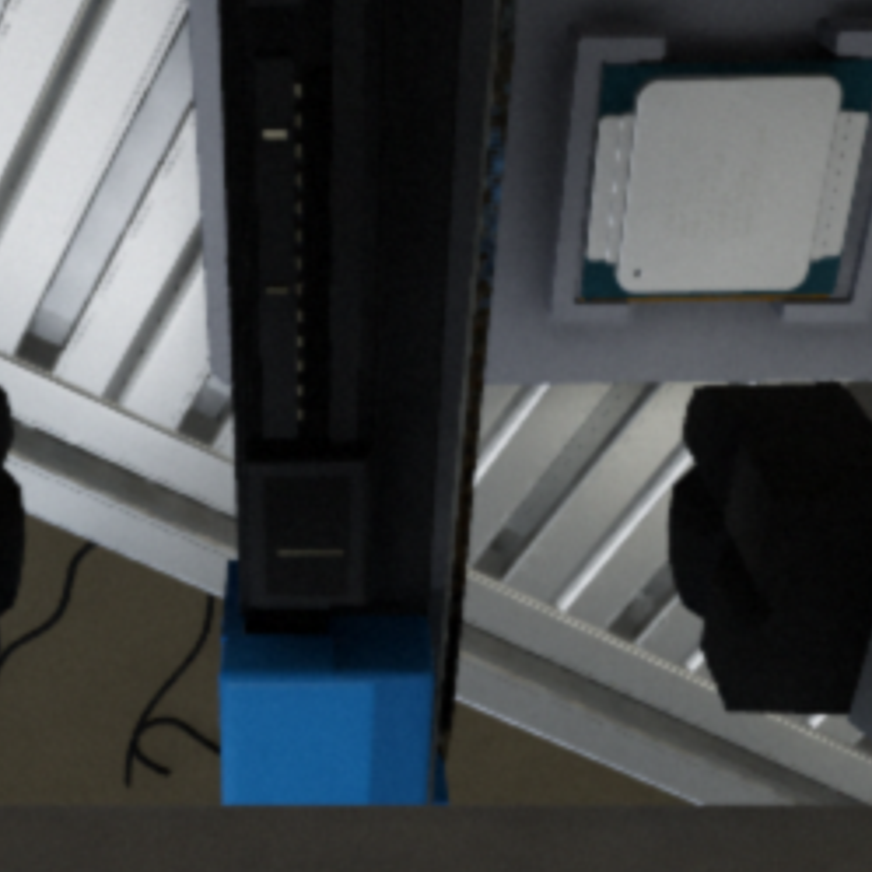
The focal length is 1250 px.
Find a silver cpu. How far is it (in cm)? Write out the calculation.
Location: (775, 131)
Edge pixels: (592, 180), (857, 180)
Span in pixels = 857 - 592 = 265 px
Real span ≈ 5.1 cm
Depth = focal length · real span / span in pixels = 1250 · 5.1 / 265 = 24.1 cm
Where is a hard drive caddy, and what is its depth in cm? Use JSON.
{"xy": [369, 85], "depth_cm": 8.2}
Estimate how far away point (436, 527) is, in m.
0.103
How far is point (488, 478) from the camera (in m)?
0.292
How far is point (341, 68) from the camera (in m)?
0.080
